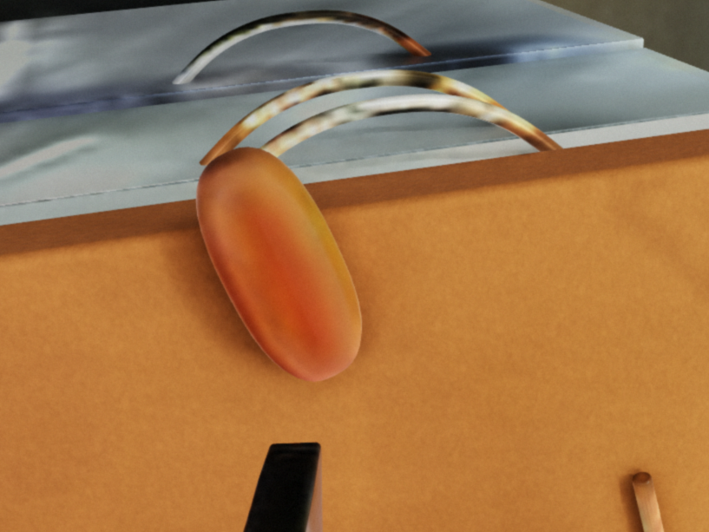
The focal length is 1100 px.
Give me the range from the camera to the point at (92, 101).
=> That's 56.8 cm.
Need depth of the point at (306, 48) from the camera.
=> About 66.0 cm from the camera.
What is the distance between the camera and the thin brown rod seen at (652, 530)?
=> Approximately 45.3 cm.
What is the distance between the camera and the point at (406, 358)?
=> I'd estimate 40.5 cm.
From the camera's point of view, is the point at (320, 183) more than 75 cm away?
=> no
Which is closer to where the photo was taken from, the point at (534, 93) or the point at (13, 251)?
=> The point at (13, 251) is nearer the lens.
